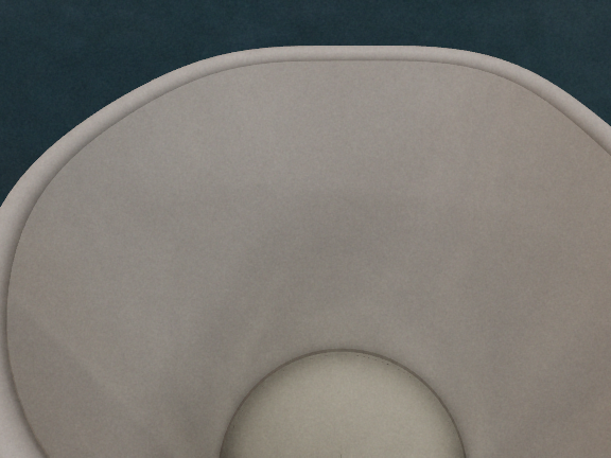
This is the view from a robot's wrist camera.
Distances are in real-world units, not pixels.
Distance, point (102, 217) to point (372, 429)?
79 mm
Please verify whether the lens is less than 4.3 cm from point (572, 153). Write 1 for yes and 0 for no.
0
